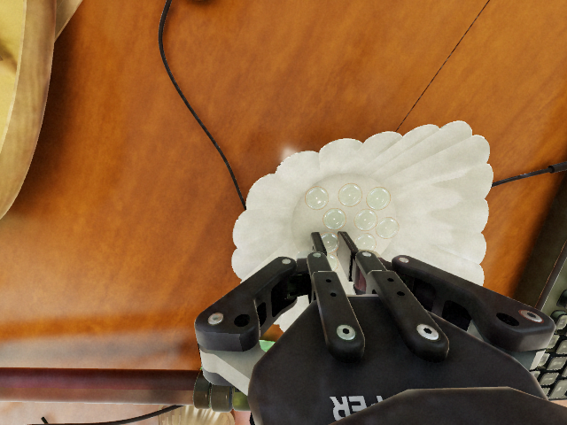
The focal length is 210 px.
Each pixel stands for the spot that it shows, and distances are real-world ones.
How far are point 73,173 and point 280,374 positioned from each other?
0.649 feet

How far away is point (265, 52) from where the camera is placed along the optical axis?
13.5 cm

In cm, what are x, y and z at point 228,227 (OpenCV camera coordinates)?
(-4.4, 1.3, 17.1)

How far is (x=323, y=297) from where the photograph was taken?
0.080 metres

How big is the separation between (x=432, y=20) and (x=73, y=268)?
32.3 centimetres

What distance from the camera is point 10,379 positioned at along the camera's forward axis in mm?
176

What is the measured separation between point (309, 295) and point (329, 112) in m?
0.121

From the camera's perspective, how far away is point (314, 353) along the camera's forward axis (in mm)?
66

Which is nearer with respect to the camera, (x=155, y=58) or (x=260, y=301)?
(x=260, y=301)

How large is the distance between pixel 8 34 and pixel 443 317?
279mm

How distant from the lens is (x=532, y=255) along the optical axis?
16.9cm

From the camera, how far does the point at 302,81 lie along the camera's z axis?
13.9 cm

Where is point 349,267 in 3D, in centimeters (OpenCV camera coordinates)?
(4.3, 3.6, 13.2)

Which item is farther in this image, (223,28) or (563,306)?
(563,306)

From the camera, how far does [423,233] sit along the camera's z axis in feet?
0.493

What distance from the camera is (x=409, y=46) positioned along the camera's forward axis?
13.2cm

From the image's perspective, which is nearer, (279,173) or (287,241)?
(279,173)
